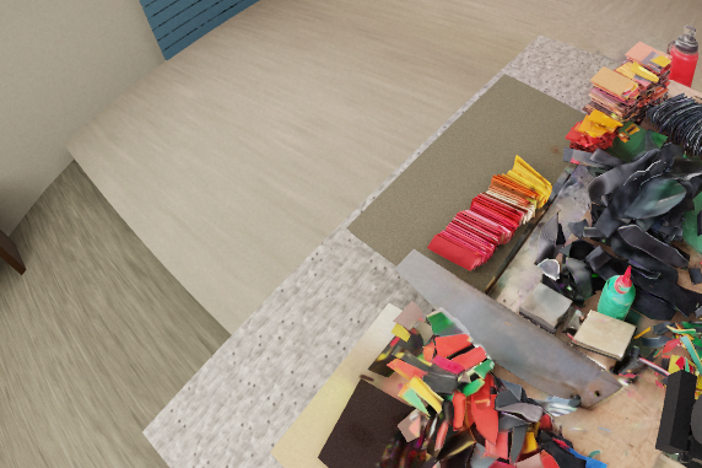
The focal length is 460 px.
Hey, how wide's the grey square block at pixel column 549, row 302?
1: 3 in
2: 9 in
3: 5 in
1
From the camera, how far is the grey square block at pixel column 549, row 302?
1: 29 in
2: 48 in
3: 10 in
4: 17 in
1
How far off is the saw blade at pixel column 475, row 311 from whoever took this picture?
1: 63 in
2: 29 in
3: 14 in
2
